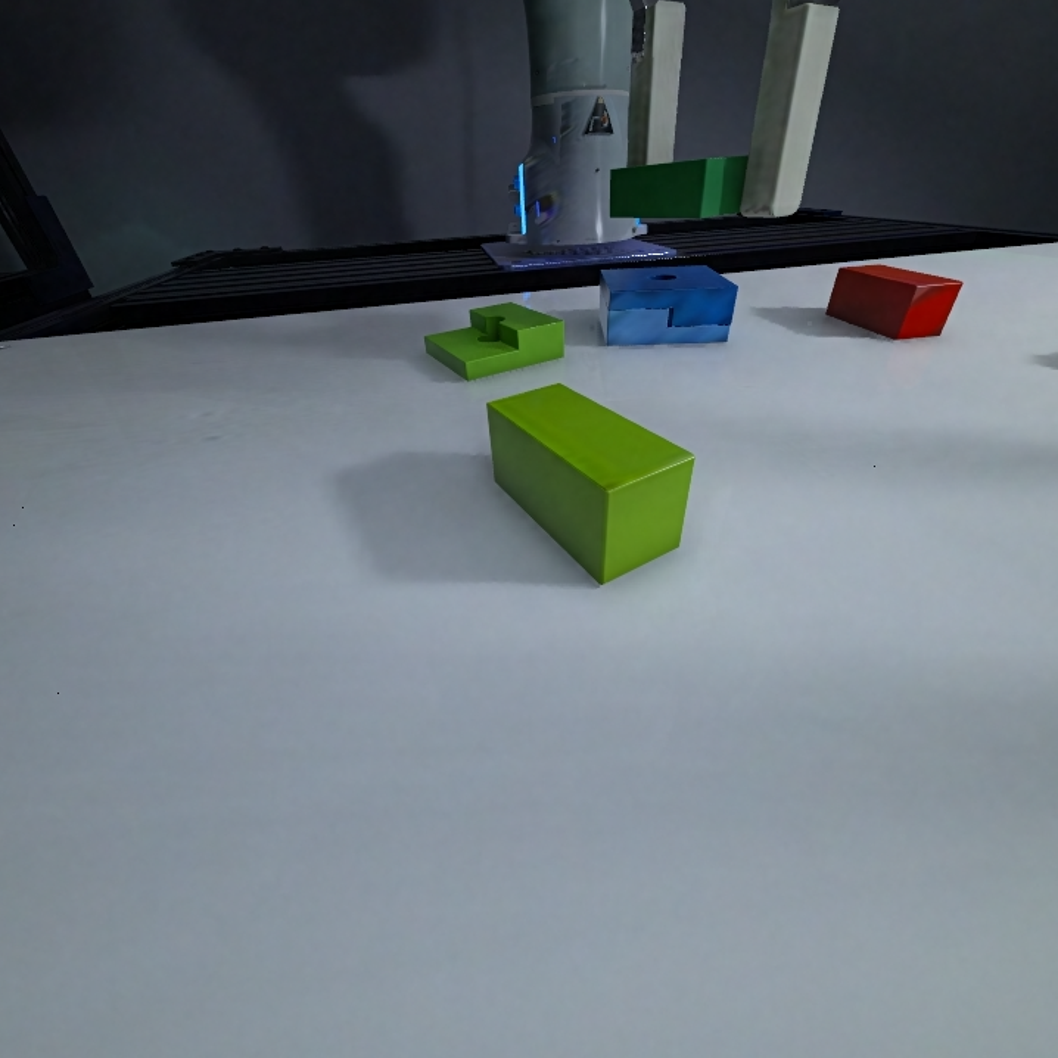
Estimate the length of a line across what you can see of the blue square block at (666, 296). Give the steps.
Real span ≈ 7.1 cm
Endpoints: (604, 298), (736, 294)
Span in pixels = √((736 − 604)² + (298 − 294)²) = 132 px
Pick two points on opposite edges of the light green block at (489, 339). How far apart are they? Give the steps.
Real span ≈ 7.9 cm
Endpoints: (430, 355), (564, 321)
Span in pixels = √((564 − 430)² + (355 − 321)²) = 138 px
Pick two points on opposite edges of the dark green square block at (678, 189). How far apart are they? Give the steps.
Real span ≈ 6.2 cm
Endpoints: (610, 195), (743, 185)
Span in pixels = √((743 − 610)² + (195 − 185)²) = 133 px
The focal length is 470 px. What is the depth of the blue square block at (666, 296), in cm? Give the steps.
Depth = focal length × real span / span in pixels = 470 × 7.1 / 132 = 25.3 cm
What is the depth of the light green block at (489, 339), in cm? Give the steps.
Depth = focal length × real span / span in pixels = 470 × 7.9 / 138 = 26.9 cm
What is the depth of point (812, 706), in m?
0.09
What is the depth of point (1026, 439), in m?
0.17
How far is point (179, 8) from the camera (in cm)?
80.3
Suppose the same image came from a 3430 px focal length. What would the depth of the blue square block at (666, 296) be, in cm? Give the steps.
Depth = focal length × real span / span in pixels = 3430 × 7.1 / 132 = 184.5 cm
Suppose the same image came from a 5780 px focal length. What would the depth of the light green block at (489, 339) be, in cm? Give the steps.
Depth = focal length × real span / span in pixels = 5780 × 7.9 / 138 = 330.9 cm
